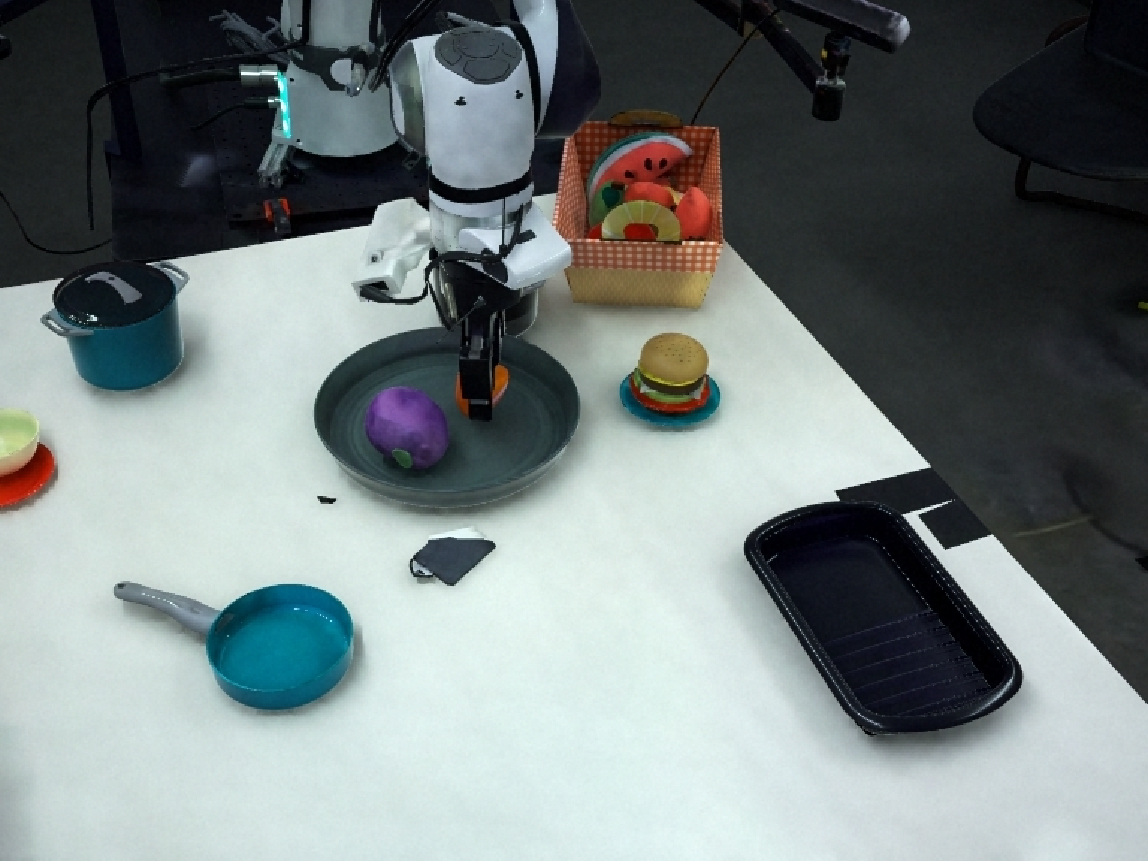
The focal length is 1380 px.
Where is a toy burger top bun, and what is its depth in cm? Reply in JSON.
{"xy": [671, 365], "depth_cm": 131.2}
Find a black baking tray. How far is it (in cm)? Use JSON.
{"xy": [876, 577], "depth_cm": 118.2}
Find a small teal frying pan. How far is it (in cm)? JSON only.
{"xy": [266, 643], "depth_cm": 110.7}
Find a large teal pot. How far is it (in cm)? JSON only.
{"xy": [156, 355], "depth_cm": 134.3}
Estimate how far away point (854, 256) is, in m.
3.043
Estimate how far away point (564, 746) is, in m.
1.038
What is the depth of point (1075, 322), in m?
2.856
